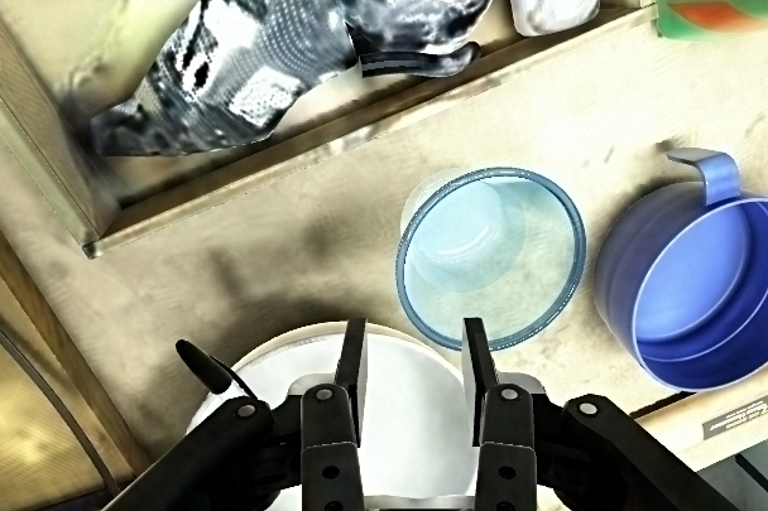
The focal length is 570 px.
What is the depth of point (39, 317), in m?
0.245
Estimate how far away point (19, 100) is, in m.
0.200
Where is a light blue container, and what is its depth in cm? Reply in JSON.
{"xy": [524, 234], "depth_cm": 26.6}
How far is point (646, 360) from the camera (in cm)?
31.3
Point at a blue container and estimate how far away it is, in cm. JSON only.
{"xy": [710, 254], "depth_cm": 32.5}
